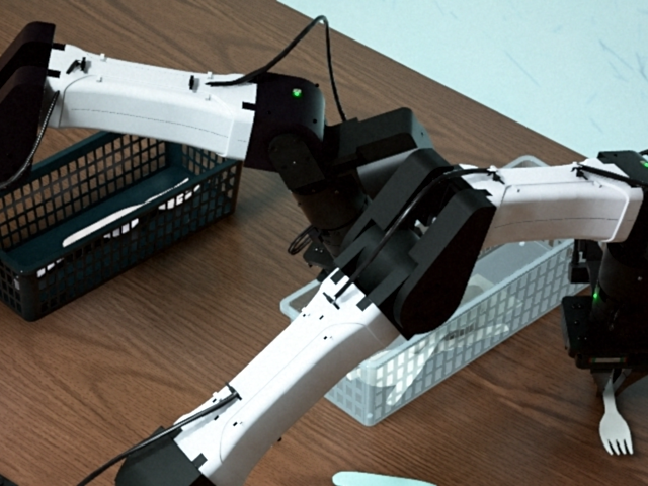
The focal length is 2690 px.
**the depth at the spot at pixel [109, 288], in m?**
2.62

**What's the distance from my viewpoint to the spot at pixel [37, 387], in m?**
2.51

**Which is closest to the camera between the dark plastic container seen at [123, 252] and the spot at pixel [257, 140]?**
spot at pixel [257, 140]

**What's the depth of the spot at pixel [189, 279] in this frame, in m?**
2.63

